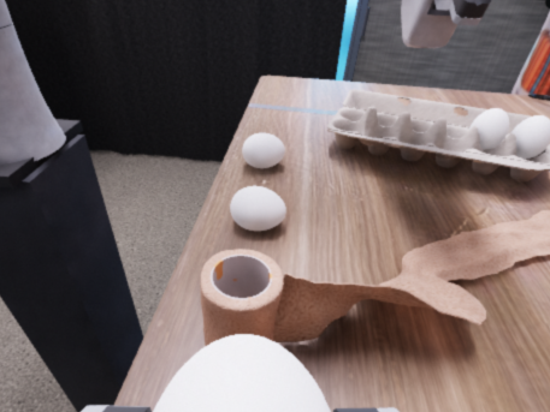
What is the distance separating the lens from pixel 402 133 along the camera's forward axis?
1.655 ft

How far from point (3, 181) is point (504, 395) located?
51.3cm

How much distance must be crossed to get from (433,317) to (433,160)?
30.0 centimetres

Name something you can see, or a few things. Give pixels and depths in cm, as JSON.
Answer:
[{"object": "grey egg carton", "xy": [366, 114], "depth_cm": 51.2}, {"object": "tan adhesive wrap", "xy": [241, 308], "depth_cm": 17.2}, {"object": "white egg", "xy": [264, 215], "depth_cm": 32.2}]

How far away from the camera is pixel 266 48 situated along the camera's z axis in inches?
72.90

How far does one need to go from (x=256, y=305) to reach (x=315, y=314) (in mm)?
62

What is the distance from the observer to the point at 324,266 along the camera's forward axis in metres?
0.314

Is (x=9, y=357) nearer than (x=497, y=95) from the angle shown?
No

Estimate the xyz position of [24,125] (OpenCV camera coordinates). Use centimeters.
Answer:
(-30.2, -9.6, 40.4)

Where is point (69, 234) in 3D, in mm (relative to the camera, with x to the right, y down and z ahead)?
(-301, 43, 479)

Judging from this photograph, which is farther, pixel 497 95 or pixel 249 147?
pixel 497 95

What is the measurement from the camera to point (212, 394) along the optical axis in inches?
2.46

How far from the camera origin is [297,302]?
208 mm

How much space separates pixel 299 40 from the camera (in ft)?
6.002

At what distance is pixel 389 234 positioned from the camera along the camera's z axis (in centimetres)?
36.0

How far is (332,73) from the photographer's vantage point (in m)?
1.906

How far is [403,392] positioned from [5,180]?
45.0cm

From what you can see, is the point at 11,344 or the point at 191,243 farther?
the point at 11,344
